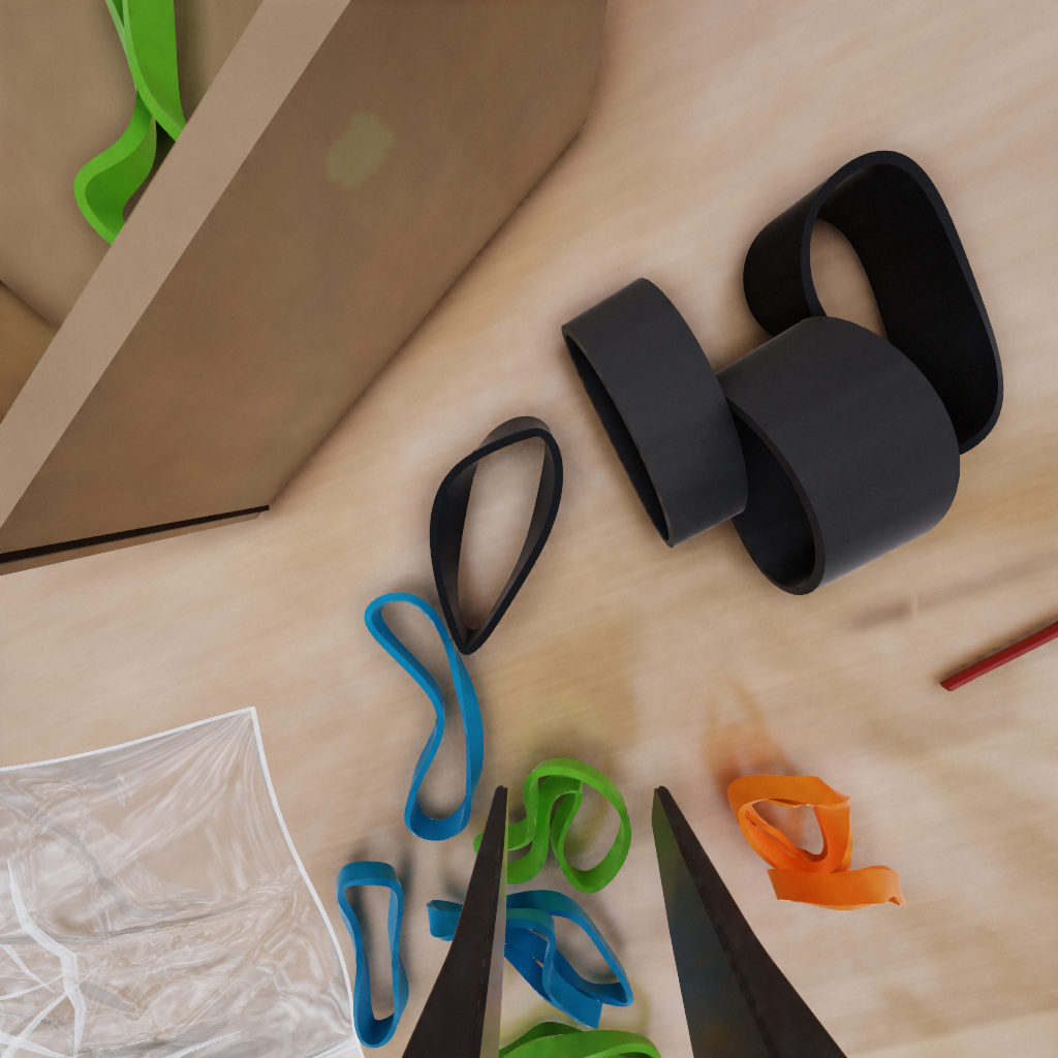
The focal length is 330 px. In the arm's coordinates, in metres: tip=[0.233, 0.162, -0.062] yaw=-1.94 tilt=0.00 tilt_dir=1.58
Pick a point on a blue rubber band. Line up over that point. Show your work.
Blue rubber band: pixel (426, 682)
Going straight down, the gripper lands at: (574, 764)
Error right in the picture ≈ -0.040 m
Error up in the picture ≈ 0.031 m
Picture right, in the arm's axes = (cos(yaw), sin(yaw)) = (cos(-1.94), sin(-1.94)) = (-0.361, -0.933)
Picture up, in the arm's axes = (-sin(yaw), cos(yaw)) = (0.933, -0.361)
Move = error right × picture right + error up × picture up = -0.040 × (-0.361, -0.933) + 0.031 × (0.933, -0.361) = (0.043, 0.026) m
Goal = tip + move = (0.233, 0.162) + (0.043, 0.026) = (0.276, 0.188) m
Distance to move = √(0.043² + 0.026²) = 0.050 m
Lined up already (within 0.02 m)? 0.050 ≥ 0.02, so no
